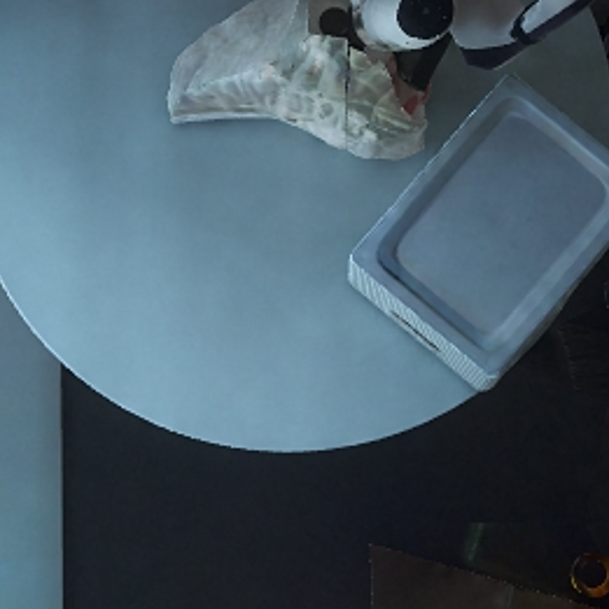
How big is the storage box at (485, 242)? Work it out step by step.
True span ≈ 37.5 cm
Opposite edges: (410, 333), (581, 128)
Apparent span = √((581 − 410)² + (333 − 128)²) = 267 px
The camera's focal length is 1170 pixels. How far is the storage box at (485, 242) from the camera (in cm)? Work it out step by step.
Distance = focal length × true span / apparent span = 1170 × 37.5 / 267 = 164.3 cm
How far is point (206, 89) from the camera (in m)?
1.667
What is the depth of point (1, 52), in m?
1.807
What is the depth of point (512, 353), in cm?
160.0
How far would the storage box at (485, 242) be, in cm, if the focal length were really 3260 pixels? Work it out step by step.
Distance = focal length × true span / apparent span = 3260 × 37.5 / 267 = 457.9 cm
